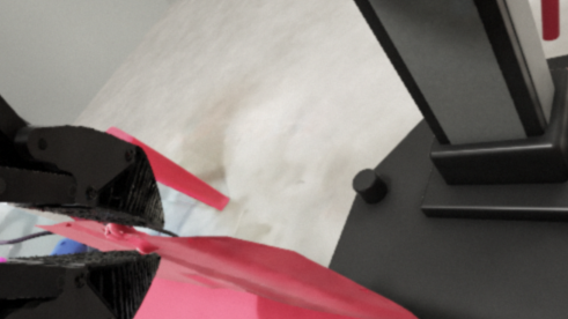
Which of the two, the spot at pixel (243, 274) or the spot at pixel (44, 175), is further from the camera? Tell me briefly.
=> The spot at pixel (243, 274) lies farther out.
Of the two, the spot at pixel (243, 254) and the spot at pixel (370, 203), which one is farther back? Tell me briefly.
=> It's the spot at pixel (370, 203).
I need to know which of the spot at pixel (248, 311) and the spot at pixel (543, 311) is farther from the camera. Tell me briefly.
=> That would be the spot at pixel (543, 311).
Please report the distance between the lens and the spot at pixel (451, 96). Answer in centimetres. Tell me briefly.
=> Roughly 54.1 centimeters from the viewpoint.
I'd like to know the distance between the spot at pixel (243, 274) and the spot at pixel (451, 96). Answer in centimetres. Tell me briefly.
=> They're about 46.2 centimeters apart.
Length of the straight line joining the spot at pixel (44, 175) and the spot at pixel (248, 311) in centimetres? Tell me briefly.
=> About 13.8 centimeters apart.
